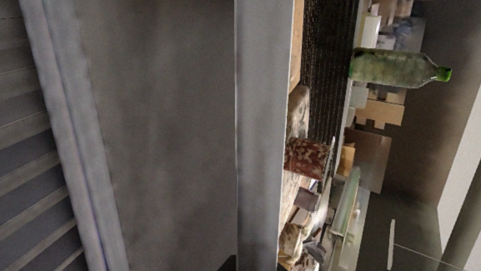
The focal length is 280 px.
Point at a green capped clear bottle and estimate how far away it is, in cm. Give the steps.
Pixel: (411, 69)
Endpoints: (391, 85), (395, 50)
Apparent size = √((395 − 391)² + (85 − 50)²) = 35 px
Physical size ≈ 7.8 cm
Distance from the camera = focal length × physical size / apparent size = 280 × 7.8 / 35 = 62.4 cm
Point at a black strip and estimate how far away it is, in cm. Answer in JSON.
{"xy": [337, 148], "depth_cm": 79.4}
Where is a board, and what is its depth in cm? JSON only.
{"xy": [258, 136], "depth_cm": 8.0}
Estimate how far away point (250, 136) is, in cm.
8.0
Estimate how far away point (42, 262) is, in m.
0.120
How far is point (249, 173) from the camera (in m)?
0.084
